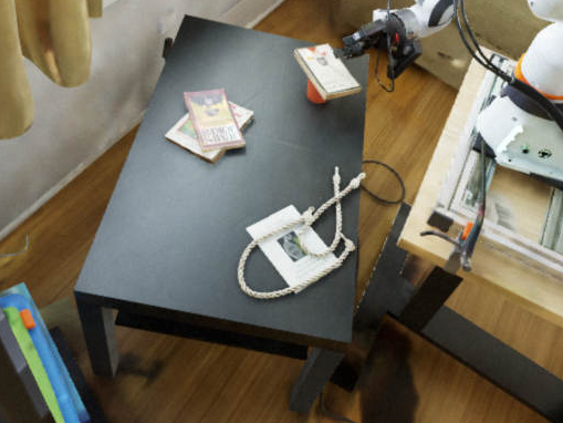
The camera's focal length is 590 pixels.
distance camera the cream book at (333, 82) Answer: roughly 1.47 metres
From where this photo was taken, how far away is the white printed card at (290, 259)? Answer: roughly 1.27 metres
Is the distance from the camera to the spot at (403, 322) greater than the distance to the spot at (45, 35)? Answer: yep
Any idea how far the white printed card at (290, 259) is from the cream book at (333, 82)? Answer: roughly 0.48 metres
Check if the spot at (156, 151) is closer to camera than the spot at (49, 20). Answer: nope
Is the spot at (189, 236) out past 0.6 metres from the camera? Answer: yep
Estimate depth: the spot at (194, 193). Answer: roughly 1.33 metres
